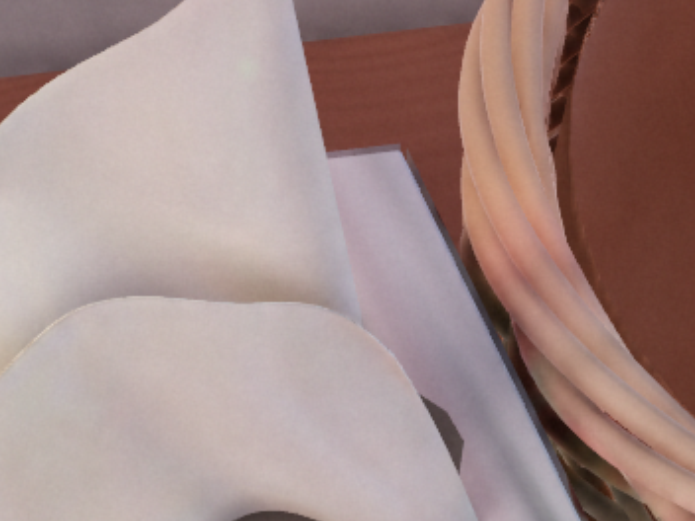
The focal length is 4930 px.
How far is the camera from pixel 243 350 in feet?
1.86

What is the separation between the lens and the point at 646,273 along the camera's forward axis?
72.5 centimetres

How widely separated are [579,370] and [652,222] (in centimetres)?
12.0

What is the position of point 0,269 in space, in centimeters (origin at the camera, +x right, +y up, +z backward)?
(-4.1, -0.1, -58.0)

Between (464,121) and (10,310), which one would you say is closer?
(10,310)

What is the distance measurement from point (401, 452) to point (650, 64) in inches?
5.42

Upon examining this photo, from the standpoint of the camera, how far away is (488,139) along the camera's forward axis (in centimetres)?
63.8

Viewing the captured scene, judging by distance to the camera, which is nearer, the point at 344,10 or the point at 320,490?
the point at 320,490

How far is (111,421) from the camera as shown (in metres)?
0.58

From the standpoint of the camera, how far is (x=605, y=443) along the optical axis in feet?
1.98

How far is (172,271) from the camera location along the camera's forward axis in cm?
58.4

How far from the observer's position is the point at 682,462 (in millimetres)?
597

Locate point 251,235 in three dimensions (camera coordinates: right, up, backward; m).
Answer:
(-0.011, 0.003, -0.574)

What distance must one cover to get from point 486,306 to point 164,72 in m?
0.09

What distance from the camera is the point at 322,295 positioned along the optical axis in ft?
1.90

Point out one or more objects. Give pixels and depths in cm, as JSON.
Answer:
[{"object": "white tissue", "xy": [101, 247], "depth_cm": 58.2}]

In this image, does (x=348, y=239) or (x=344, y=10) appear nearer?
(x=348, y=239)
